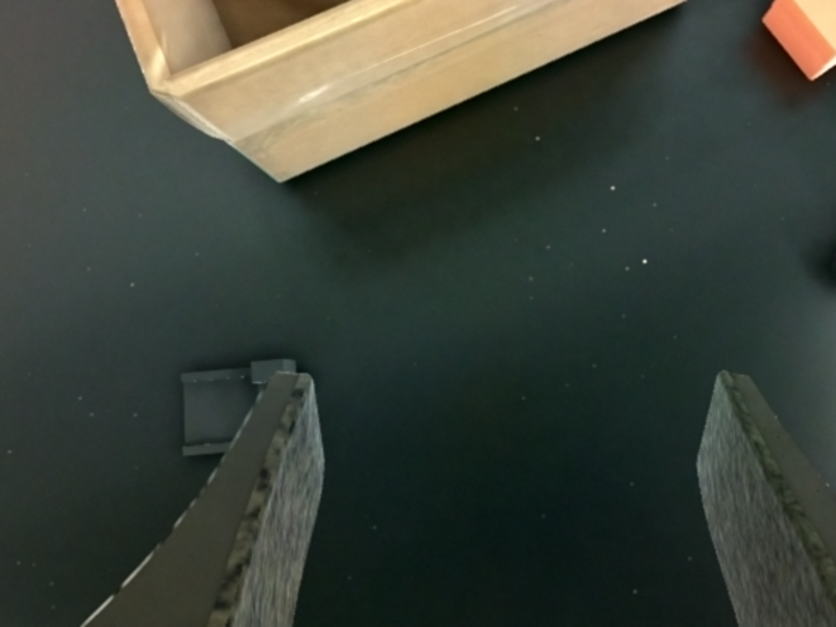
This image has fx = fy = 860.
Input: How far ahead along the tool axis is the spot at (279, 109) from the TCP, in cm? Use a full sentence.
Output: Counting only the direction the gripper points, the spot at (279, 109) is ahead of the jaw tips by 15.3 cm.
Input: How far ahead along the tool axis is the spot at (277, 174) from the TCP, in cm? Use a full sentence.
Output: Counting only the direction the gripper points, the spot at (277, 174) is ahead of the jaw tips by 20.5 cm.
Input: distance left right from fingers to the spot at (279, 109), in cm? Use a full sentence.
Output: Centering the tool tip on the spot at (279, 109) calls for a sideways translation of 6.8 cm to the left.
